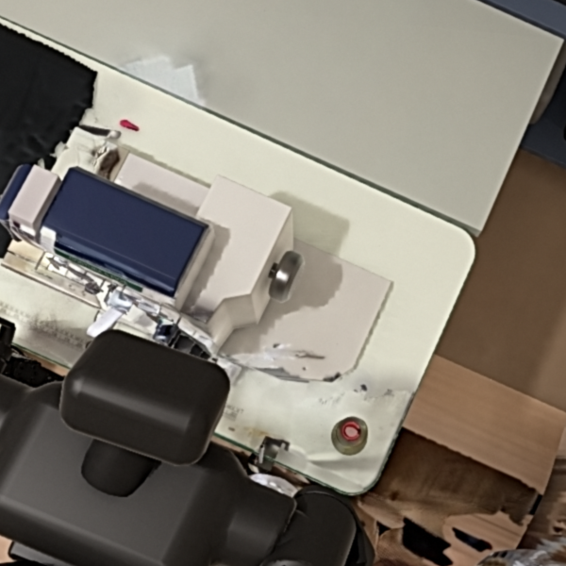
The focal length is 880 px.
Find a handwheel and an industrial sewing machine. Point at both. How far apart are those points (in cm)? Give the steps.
Handwheel: pixel (282, 277), depth ~ 144.6 cm
Industrial sewing machine: pixel (174, 238), depth ~ 131.7 cm
Offset across the image ~ 15.3 cm
Depth offset = 144.6 - 131.7 = 12.9 cm
Distance = sqrt(offset across the image**2 + depth offset**2) = sqrt(15.3**2 + 12.9**2) = 20.0 cm
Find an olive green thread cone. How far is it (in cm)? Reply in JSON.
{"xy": [341, 443], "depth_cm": 149.5}
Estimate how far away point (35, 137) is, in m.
1.621
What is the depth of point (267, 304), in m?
1.615
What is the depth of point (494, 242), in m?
2.423
